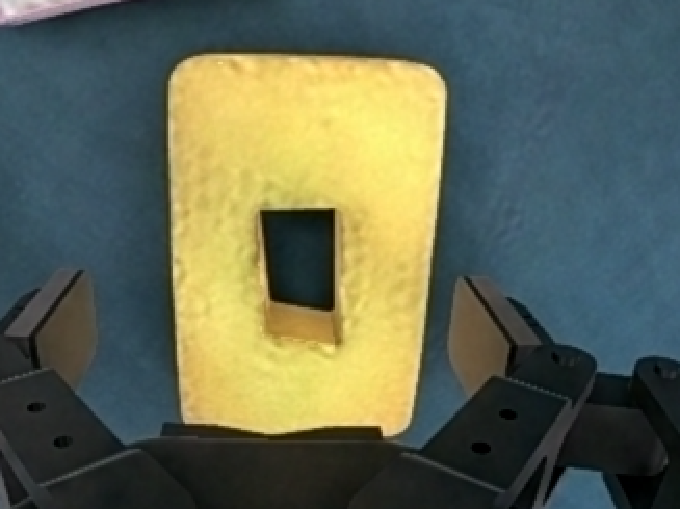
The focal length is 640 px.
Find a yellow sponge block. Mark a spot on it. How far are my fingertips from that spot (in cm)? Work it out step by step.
Where the fingertips would meet: pixel (273, 301), depth ≈ 15.2 cm
Yellow sponge block: pixel (221, 179), depth ≈ 16.1 cm
Forward = object depth − fingertip depth = 16.1 − 15.2 = 0.9 cm
Right of the fingertips ≈ -1.4 cm
Down from the fingertips ≈ -3.0 cm
Straight-line distance = √(forward² + right² + down²) = √(0.9² + (-1.4)² + (-3.0)²) = 3.4 cm
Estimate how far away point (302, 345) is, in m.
0.176
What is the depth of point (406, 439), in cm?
21.6
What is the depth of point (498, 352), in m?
0.115
